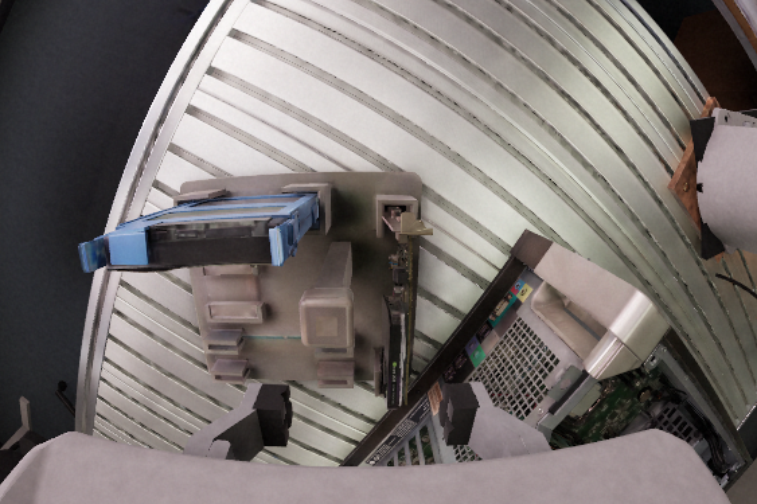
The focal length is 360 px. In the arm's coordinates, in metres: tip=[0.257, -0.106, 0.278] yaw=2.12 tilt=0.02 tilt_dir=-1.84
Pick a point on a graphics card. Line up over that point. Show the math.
Graphics card: pixel (400, 329)
Going straight down, the gripper lands at: (363, 256)
Error right in the picture: about 0.026 m
Error up in the picture: about -0.036 m
Picture right, in the arm's axes = (cos(yaw), sin(yaw)) = (cos(2.12), sin(2.12)) = (-0.522, 0.853)
Picture up, in the arm's axes = (-sin(yaw), cos(yaw)) = (-0.853, -0.522)
Move = error right * picture right + error up * picture up = 0.026 * (-0.522, 0.853) + (-0.036) * (-0.853, -0.522) = (0.017, 0.041) m
Goal = tip + move = (0.257, -0.106) + (0.017, 0.041) = (0.274, -0.065) m
Distance to move = sqrt(0.017^2 + 0.041^2) = 0.044 m
Lined up before the move (within 0.02 m)? 0.044 >= 0.02, so no
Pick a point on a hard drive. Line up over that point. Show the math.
Hard drive: pixel (246, 239)
Going straight down, the gripper lands at: (363, 256)
Error right in the picture: about -0.056 m
Error up in the picture: about 0.050 m
Picture right, in the arm's axes = (cos(yaw), sin(yaw)) = (cos(2.12), sin(2.12)) = (-0.522, 0.853)
Picture up, in the arm's axes = (-sin(yaw), cos(yaw)) = (-0.853, -0.522)
Move = error right * picture right + error up * picture up = -0.056 * (-0.522, 0.853) + 0.050 * (-0.853, -0.522) = (-0.013, -0.074) m
Goal = tip + move = (0.257, -0.106) + (-0.013, -0.074) = (0.244, -0.180) m
Distance to move = sqrt((-0.013)^2 + (-0.074)^2) = 0.075 m
Lined up before the move (within 0.02 m)? 0.075 >= 0.02, so no
